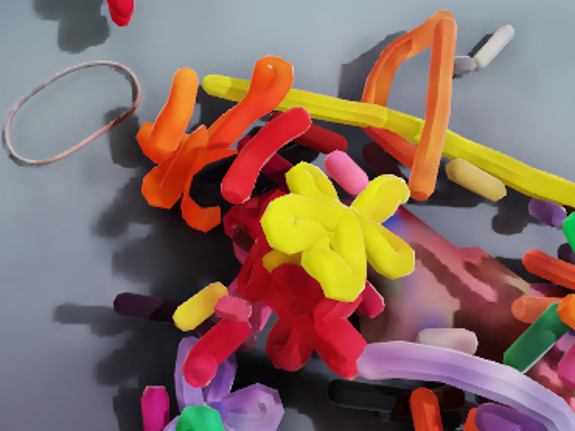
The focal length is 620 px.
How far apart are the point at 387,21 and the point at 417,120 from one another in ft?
0.149

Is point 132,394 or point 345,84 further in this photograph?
point 345,84

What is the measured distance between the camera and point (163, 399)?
16.4 cm

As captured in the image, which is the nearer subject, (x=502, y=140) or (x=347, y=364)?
(x=347, y=364)

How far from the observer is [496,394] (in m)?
0.128

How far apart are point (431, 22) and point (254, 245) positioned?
0.090m

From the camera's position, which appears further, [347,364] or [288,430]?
[288,430]

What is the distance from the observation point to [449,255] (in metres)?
0.174

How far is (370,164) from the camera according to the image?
0.604 feet

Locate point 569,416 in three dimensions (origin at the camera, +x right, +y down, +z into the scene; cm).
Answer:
(5.7, 4.1, 12.7)

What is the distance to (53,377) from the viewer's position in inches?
7.04

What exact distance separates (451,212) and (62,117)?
0.129 metres

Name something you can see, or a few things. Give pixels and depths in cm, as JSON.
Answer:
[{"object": "bright yellow flower", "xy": [333, 238], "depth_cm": 13.9}, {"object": "orange flower", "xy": [202, 143], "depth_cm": 18.3}]

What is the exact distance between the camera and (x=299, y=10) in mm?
210

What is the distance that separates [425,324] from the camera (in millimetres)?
161

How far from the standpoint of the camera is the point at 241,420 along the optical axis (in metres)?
0.156

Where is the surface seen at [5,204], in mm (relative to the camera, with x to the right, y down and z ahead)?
(-91, -3, 197)

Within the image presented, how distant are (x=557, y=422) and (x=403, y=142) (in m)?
0.083
